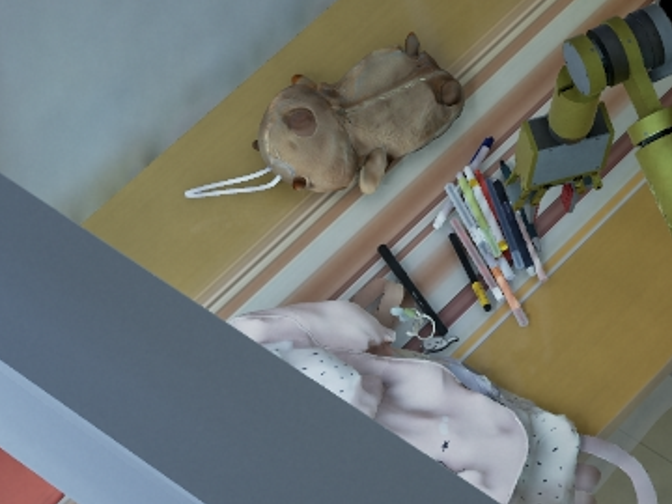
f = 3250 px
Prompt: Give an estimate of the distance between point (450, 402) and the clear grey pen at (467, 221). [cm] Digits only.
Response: 29

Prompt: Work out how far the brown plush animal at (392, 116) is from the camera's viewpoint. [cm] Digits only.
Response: 379

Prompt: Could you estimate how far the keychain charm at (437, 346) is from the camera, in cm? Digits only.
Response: 361

